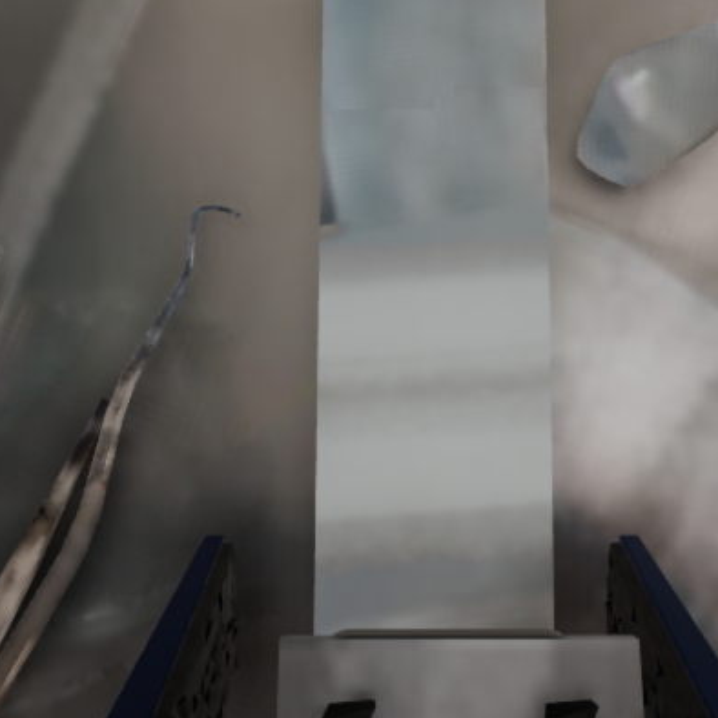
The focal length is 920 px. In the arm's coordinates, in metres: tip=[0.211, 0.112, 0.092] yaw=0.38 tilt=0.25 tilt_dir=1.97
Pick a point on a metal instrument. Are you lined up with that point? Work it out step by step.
Metal instrument: pixel (79, 542)
Where the gripper would land: (420, 581)
Offset right in the picture ≈ -0.070 m
Offset up in the picture ≈ 0.009 m
Picture right, in the arm's axes = (cos(yaw), sin(yaw)) = (cos(0.38), sin(0.38)) = (0.929, 0.371)
Picture up, in the arm's axes = (-sin(yaw), cos(yaw)) = (-0.371, 0.929)
Move = offset right × picture right + offset up × picture up = -0.070 × (0.929, 0.371) + 0.009 × (-0.371, 0.929) = (-0.068, -0.018) m
Goal = tip + move = (0.211, 0.112) + (-0.068, -0.018) = (0.143, 0.094) m
Distance to move = √((-0.068)² + (-0.018)²) = 0.070 m
Lined up (within 0.02 m)? 0.070 ≥ 0.02, so no
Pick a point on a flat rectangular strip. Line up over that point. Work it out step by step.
Flat rectangular strip: pixel (398, 19)
Where the gripper would land: (420, 581)
Offset right in the picture ≈ -0.005 m
Offset up in the picture ≈ 0.120 m
Picture right, in the arm's axes = (cos(yaw), sin(yaw)) = (cos(0.38), sin(0.38)) = (0.929, 0.371)
Picture up, in the arm's axes = (-sin(yaw), cos(yaw)) = (-0.371, 0.929)
Move = offset right × picture right + offset up × picture up = -0.005 × (0.929, 0.371) + 0.120 × (-0.371, 0.929) = (-0.049, 0.110) m
Goal = tip + move = (0.211, 0.112) + (-0.049, 0.110) = (0.162, 0.222) m
Distance to move = √((-0.049)² + 0.110²) = 0.120 m
Lined up to begin with (within 0.02 m)? 0.120 ≥ 0.02, so no
